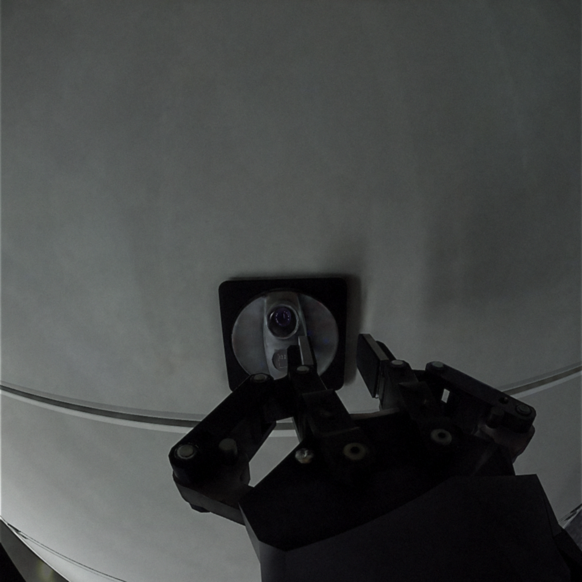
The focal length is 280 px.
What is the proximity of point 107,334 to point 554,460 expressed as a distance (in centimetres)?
63.8

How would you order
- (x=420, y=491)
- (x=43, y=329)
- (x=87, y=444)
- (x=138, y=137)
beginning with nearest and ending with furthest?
(x=420, y=491), (x=138, y=137), (x=43, y=329), (x=87, y=444)

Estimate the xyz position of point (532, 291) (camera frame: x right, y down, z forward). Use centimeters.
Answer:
(22.3, 0.0, 19.6)

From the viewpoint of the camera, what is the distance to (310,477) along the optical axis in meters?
0.067

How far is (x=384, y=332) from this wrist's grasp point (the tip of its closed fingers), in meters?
0.055

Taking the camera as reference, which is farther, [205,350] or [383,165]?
[205,350]

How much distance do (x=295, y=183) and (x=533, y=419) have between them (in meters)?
0.180

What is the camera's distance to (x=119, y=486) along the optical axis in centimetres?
24.2

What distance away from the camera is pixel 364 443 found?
6.6cm

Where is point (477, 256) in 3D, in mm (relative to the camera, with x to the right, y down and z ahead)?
(145, -27, 188)

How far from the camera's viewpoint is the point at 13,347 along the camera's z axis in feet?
0.654

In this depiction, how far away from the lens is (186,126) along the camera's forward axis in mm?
164

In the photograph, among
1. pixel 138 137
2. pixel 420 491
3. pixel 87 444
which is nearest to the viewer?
pixel 420 491

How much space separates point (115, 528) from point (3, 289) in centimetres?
38.4

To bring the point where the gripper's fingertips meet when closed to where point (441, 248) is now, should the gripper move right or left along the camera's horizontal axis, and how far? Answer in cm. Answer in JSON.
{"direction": "right", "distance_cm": 8.5}

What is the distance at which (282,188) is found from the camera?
0.177m

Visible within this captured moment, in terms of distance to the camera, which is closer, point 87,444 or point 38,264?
point 38,264

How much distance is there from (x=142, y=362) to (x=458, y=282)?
0.257m

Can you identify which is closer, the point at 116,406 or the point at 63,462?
the point at 116,406

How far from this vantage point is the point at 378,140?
0.556 ft

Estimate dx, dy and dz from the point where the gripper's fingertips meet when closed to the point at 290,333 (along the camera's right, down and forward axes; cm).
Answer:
(-2.6, -0.8, 1.3)

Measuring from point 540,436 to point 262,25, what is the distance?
54.0 cm

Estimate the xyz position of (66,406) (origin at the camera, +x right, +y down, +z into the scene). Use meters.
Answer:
(-0.238, 0.122, 0.218)

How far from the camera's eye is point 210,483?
68 mm

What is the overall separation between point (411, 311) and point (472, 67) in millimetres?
217

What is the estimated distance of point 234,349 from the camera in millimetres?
196

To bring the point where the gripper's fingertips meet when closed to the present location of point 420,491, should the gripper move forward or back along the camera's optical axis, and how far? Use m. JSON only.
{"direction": "back", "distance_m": 0.111}
